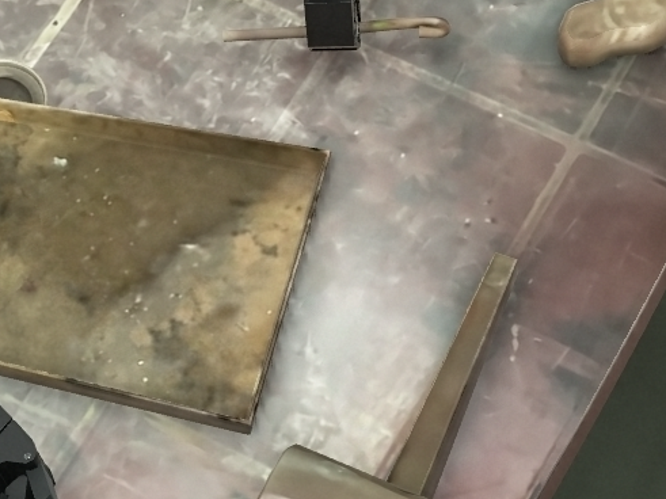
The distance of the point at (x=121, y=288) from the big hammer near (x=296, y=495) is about 0.17 m.
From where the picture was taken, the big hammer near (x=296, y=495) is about 1.29 m away.
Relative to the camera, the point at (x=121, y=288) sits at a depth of 1.39 m.
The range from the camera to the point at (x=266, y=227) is 1.40 m.
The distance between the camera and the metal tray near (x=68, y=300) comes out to 1.39 m.
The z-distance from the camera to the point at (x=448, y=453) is 1.33 m.
